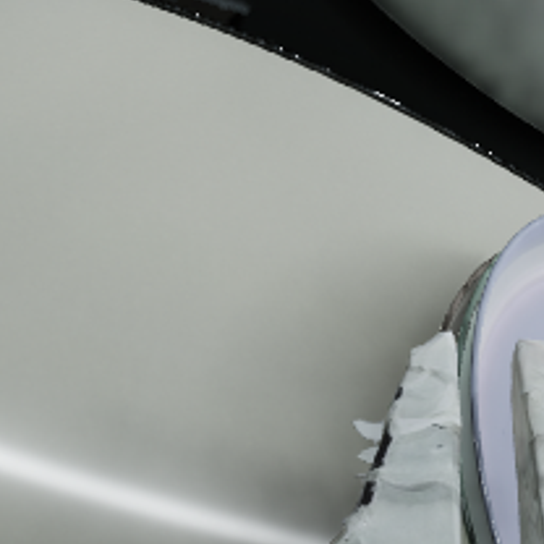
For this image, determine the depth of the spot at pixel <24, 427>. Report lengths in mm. 135 mm
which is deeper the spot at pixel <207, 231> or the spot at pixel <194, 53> the spot at pixel <194, 53>
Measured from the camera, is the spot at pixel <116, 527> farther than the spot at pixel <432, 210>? no
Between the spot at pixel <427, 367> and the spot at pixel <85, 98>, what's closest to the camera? the spot at pixel <427, 367>
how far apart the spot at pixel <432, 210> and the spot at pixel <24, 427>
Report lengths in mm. 163 mm
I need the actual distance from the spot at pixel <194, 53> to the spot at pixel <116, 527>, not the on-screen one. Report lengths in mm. 174 mm
